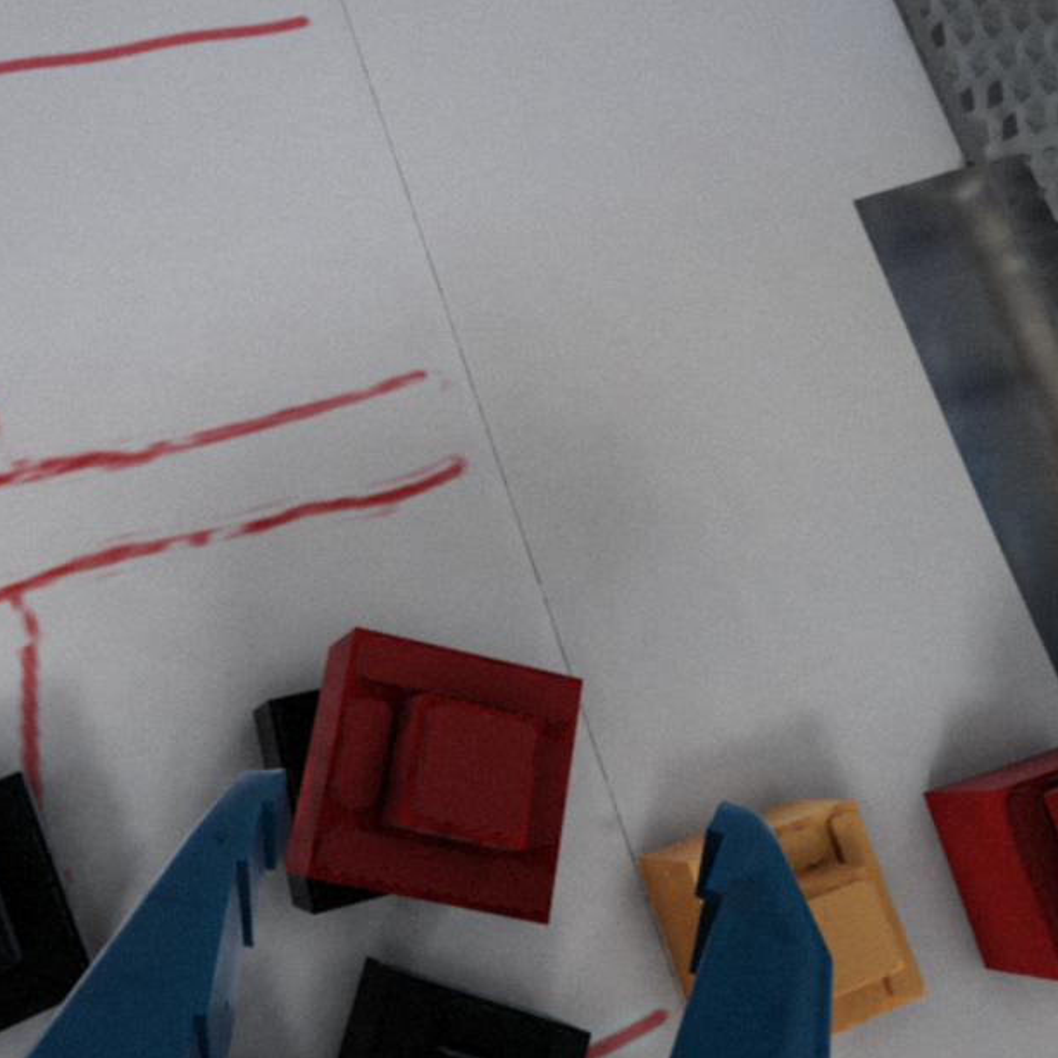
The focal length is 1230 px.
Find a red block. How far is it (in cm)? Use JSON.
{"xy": [386, 798], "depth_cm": 15.5}
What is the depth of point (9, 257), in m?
0.22
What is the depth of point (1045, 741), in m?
0.23
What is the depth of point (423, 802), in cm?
14.6
